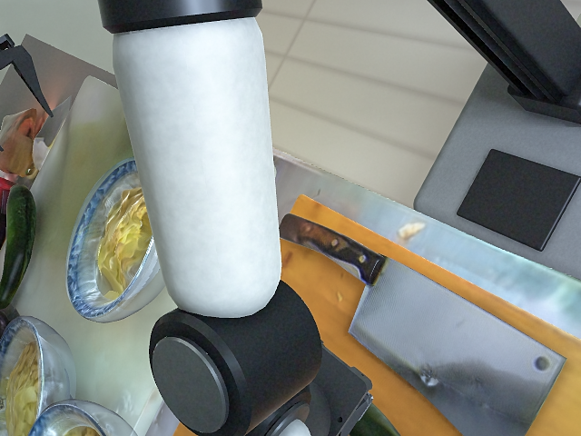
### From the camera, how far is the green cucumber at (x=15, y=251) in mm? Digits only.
1123

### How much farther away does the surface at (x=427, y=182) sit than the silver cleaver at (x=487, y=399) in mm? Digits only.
898

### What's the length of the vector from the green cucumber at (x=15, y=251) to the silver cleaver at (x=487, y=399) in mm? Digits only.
897

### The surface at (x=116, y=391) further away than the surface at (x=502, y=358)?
yes

